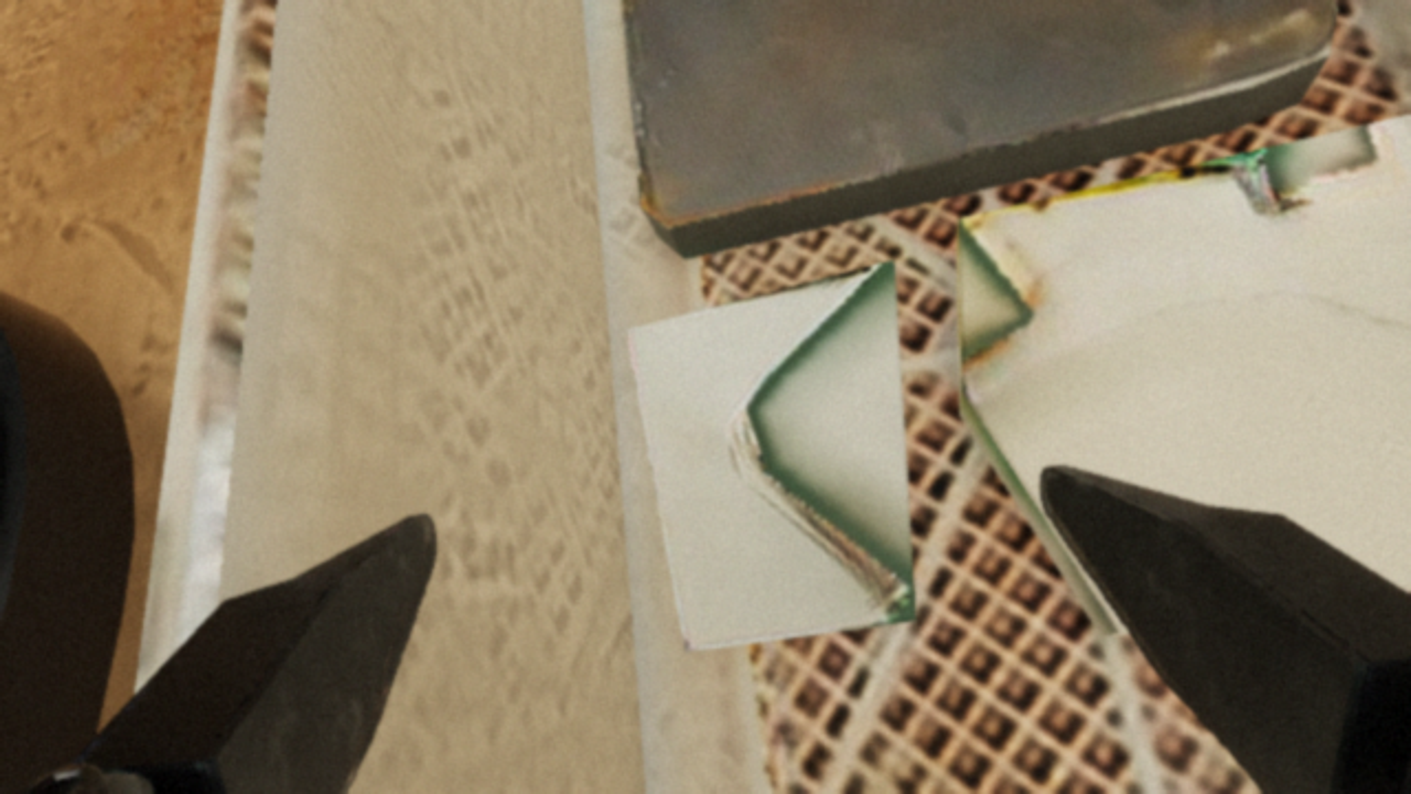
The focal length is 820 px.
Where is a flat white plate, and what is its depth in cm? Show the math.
Location: (766, 514)
Edge pixels: (760, 295), (808, 634)
Span in the image = √((808 - 760)² + (634 - 295)²) = 342 px
Real span ≈ 11.9 cm
Distance = focal length · real span / span in the image = 820 · 11.9 / 342 = 28.5 cm
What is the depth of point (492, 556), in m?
0.201
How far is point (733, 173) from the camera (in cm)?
29.6
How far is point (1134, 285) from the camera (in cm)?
24.7
